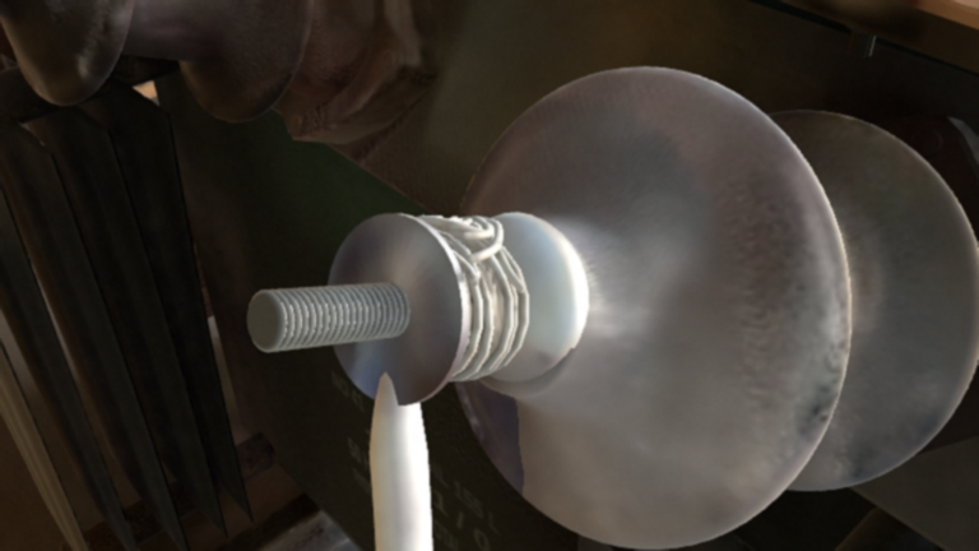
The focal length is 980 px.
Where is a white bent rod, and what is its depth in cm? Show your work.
Position in the image: (409, 448)
Edges: (369, 464), (428, 460)
Size in the image = √((428 - 369)² + (464 - 460)²) = 59 px
Physical size ≈ 1.3 cm
Distance from the camera = focal length × physical size / size in the image = 980 × 1.3 / 59 = 21.6 cm
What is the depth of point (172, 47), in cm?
52.5
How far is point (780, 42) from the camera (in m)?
0.438
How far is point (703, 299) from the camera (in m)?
0.238
